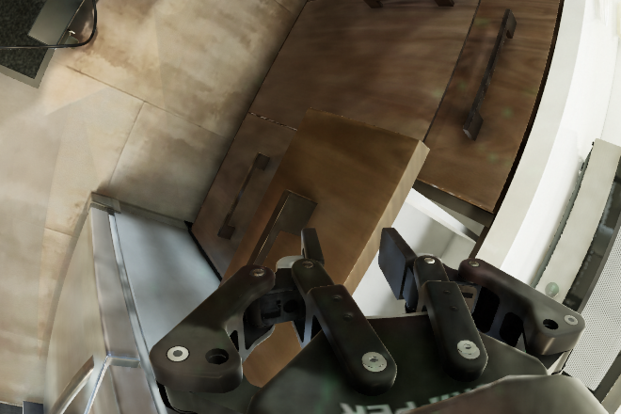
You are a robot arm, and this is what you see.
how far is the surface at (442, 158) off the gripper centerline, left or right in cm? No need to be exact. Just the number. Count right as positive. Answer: +20
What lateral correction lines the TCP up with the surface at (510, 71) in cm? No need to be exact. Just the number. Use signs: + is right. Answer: +30
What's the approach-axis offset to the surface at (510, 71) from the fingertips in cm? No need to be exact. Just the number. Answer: 27
